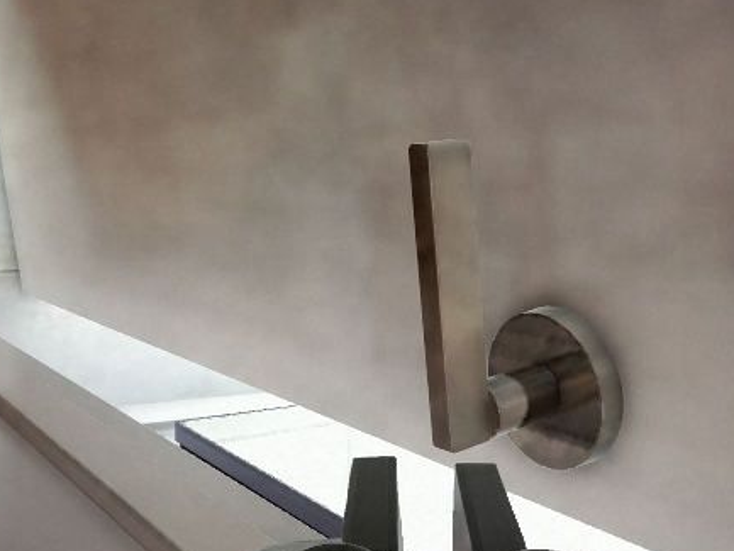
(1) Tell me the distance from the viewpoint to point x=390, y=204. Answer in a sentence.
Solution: The camera sees point x=390, y=204 at a depth of 465 millimeters.
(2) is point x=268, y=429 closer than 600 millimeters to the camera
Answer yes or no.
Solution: No
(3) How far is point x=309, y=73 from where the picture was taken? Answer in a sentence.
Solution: The depth of point x=309, y=73 is 507 millimeters.
